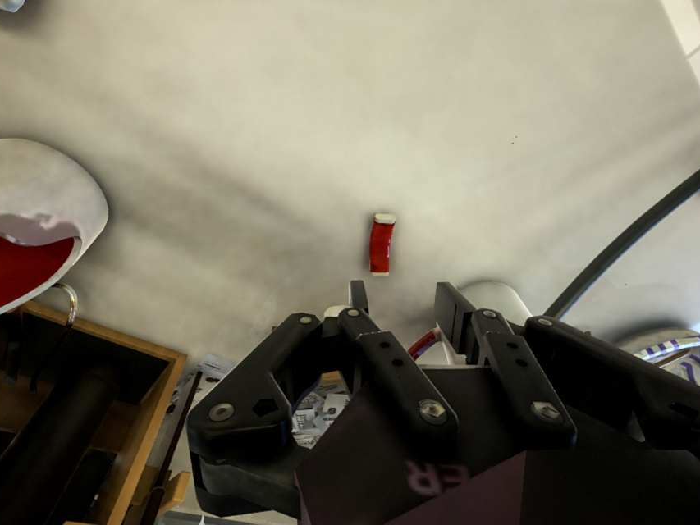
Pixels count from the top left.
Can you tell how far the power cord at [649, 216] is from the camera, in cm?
Roughly 17.8 centimetres.
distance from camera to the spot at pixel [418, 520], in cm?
The depth is 4.0 centimetres.
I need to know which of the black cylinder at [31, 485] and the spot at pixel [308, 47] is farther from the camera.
I'd go with the black cylinder at [31, 485].
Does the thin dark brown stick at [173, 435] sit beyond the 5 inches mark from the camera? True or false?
true
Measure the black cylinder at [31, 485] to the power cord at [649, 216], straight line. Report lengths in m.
Straight line: 0.448 metres.
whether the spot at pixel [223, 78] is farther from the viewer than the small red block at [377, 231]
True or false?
false
